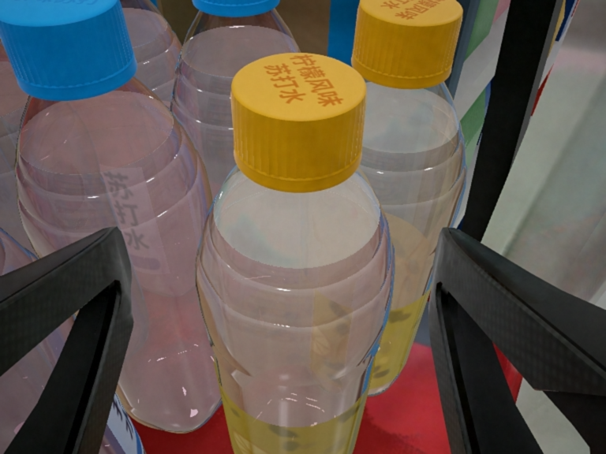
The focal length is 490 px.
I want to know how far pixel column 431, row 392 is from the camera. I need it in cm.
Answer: 26.6 cm
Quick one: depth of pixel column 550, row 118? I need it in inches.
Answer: 8.2 in
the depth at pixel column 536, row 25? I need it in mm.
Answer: 235 mm
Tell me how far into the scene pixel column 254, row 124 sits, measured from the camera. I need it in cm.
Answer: 10.0 cm
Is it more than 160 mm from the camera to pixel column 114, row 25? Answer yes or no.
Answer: No
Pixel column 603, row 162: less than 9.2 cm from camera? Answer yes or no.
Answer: No
